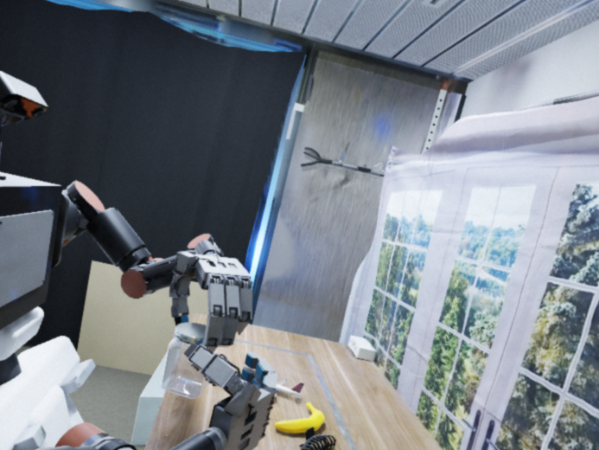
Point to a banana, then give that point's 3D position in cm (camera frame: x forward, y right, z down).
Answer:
(315,416), at (101.4, 3.8, 48.2)

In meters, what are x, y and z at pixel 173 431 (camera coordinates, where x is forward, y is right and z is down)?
(0.846, -0.275, 0.448)

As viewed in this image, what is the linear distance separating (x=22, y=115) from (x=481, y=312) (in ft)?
3.708

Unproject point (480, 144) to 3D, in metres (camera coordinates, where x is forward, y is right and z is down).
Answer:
(1.277, 0.507, -0.222)

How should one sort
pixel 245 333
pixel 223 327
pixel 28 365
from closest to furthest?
1. pixel 223 327
2. pixel 28 365
3. pixel 245 333

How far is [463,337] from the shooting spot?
1136 mm

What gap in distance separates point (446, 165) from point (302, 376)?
0.817 meters

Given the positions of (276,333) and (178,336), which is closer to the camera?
(178,336)

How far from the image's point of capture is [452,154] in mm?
1395

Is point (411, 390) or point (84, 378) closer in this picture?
point (84, 378)

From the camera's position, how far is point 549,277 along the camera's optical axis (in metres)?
0.927

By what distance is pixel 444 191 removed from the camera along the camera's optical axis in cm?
139.0

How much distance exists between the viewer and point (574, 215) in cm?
91.0

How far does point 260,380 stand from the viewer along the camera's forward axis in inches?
30.15

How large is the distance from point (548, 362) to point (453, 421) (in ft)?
1.091

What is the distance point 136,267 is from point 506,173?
1.017 m

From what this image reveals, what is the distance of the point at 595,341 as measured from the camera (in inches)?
31.11

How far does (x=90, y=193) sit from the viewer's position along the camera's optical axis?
4.044ft
